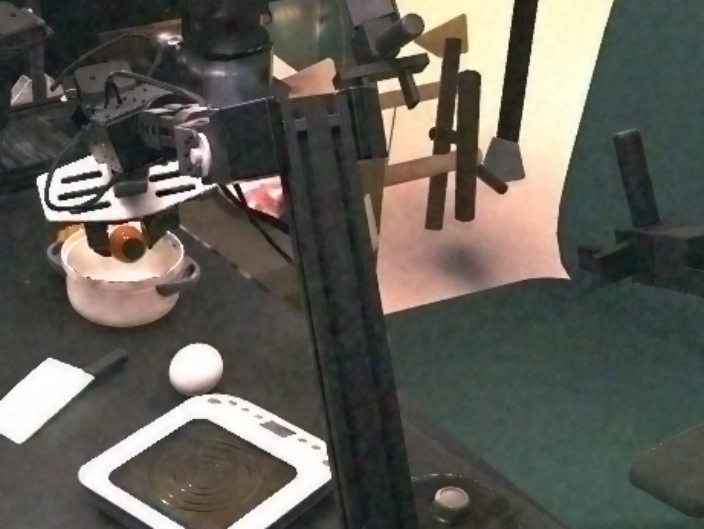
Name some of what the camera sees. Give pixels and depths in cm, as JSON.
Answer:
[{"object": "toy cleaver", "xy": [37, 401], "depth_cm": 123.8}, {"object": "toy cooker", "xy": [222, 451], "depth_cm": 115.2}]

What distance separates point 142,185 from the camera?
47.36 inches

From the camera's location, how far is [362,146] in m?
0.798

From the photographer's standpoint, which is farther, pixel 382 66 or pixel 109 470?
pixel 382 66

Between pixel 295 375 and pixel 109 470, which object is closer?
pixel 109 470

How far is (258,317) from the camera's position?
139.0cm

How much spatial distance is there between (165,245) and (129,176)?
23.3cm

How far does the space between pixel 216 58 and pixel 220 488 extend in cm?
73.0

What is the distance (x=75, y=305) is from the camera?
135.6 cm

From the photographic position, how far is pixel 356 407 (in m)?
0.789

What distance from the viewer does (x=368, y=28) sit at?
4.866 feet

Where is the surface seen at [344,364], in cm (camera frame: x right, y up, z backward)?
(-0.4, -5.5, -79.2)

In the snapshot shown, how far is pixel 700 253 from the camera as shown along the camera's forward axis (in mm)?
1201

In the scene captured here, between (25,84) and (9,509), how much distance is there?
734 mm

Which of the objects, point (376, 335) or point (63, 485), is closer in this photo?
point (376, 335)

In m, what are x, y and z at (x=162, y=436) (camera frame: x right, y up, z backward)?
(-0.154, -0.140, -1.164)

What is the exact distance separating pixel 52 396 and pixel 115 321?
4.91 inches

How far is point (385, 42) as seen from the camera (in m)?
1.450
